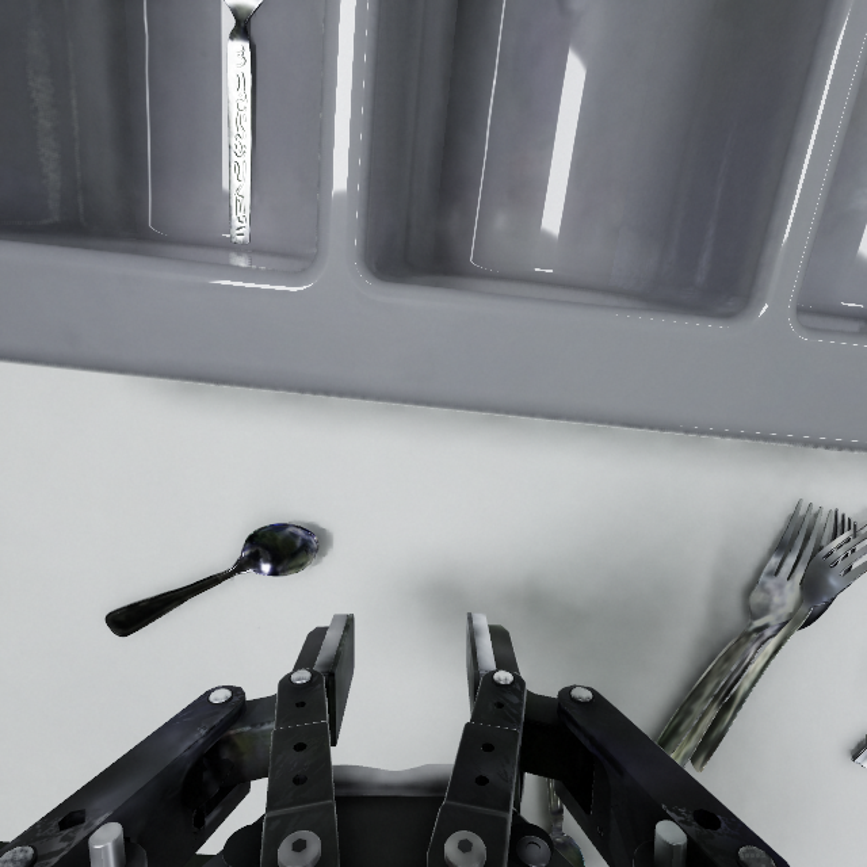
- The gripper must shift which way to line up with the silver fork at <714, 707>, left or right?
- Right.
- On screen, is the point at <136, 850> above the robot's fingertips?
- No.
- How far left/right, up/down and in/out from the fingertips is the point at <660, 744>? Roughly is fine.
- 0.14 m right; 0.13 m down; 0.11 m forward.
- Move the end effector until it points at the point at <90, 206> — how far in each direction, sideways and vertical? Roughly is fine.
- 0.13 m left; 0.15 m up.
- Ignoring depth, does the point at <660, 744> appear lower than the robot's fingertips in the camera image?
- Yes.
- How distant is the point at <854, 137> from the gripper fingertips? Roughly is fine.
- 0.27 m.
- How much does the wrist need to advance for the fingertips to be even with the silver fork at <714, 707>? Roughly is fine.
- 0.10 m.
